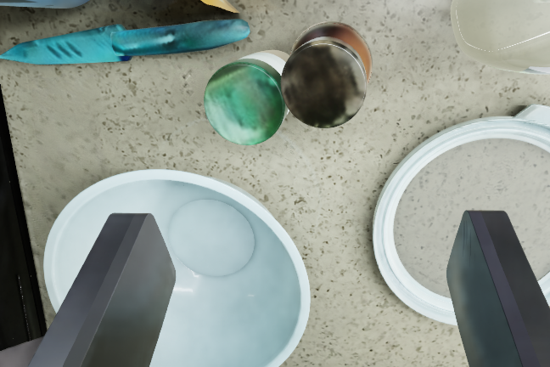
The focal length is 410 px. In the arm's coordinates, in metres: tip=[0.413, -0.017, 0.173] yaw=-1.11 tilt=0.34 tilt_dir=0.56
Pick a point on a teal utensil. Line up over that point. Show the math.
Teal utensil: at (154, 37)
Spot straight below the gripper: (329, 105)
Gap right in the picture ≈ -0.126 m
Gap up in the picture ≈ 0.031 m
Picture right, in the arm's axes = (cos(yaw), sin(yaw)) = (cos(-1.11), sin(-1.11)) = (0.445, -0.896)
Picture up, in the arm's axes = (-sin(yaw), cos(yaw)) = (0.896, 0.445)
Move = gap right × picture right + gap up × picture up = -0.126 × (0.445, -0.896) + 0.031 × (0.896, 0.445) = (-0.028, 0.127) m
Target = tip + move = (0.413, -0.017) + (-0.028, 0.127) = (0.385, 0.110) m
Distance to move = √((-0.028)² + 0.127²) = 0.130 m
Lined up already (within 0.02 m)? 0.130 ≥ 0.02, so no
